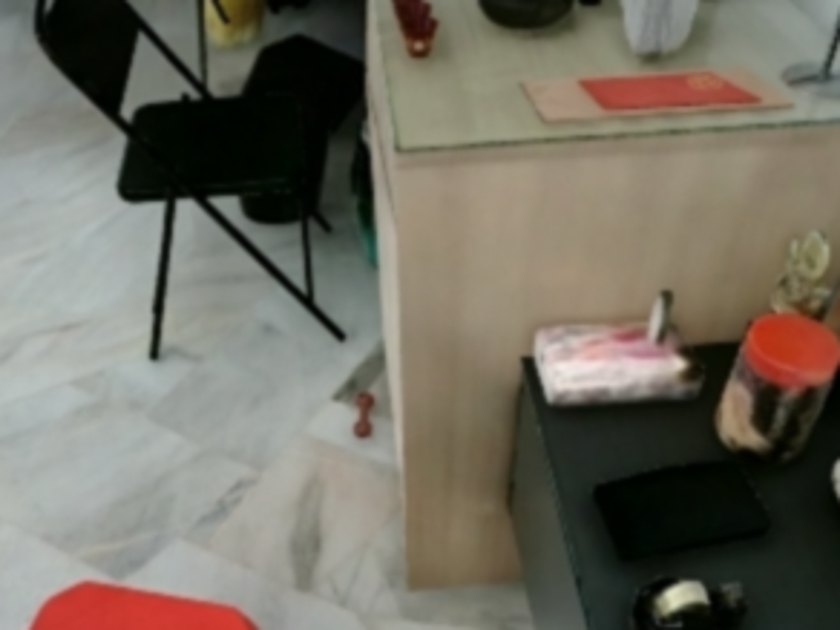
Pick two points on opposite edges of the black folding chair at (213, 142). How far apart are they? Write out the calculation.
Physical size ≈ 44.3 cm
Edge pixels: (117, 177), (301, 112)
Size in pixels = √((301 - 117)² + (177 - 112)²) = 195 px
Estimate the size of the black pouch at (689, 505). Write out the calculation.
Physical size ≈ 18.4 cm
Edge pixels: (601, 523), (756, 493)
Size in pixels = √((756 - 601)² + (523 - 493)²) = 158 px
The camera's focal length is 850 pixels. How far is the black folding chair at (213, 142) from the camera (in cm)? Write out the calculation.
Depth = focal length × physical size / size in pixels = 850 × 44.3 / 195 = 193.1 cm
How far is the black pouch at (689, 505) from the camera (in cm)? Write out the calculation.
Depth = focal length × physical size / size in pixels = 850 × 18.4 / 158 = 99.0 cm
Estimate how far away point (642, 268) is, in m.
1.082
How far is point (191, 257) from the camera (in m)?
2.296
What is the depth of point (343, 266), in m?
2.256
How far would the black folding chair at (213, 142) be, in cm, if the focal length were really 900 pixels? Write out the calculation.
Depth = focal length × physical size / size in pixels = 900 × 44.3 / 195 = 204.5 cm
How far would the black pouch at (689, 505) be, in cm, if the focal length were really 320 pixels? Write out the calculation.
Depth = focal length × physical size / size in pixels = 320 × 18.4 / 158 = 37.3 cm
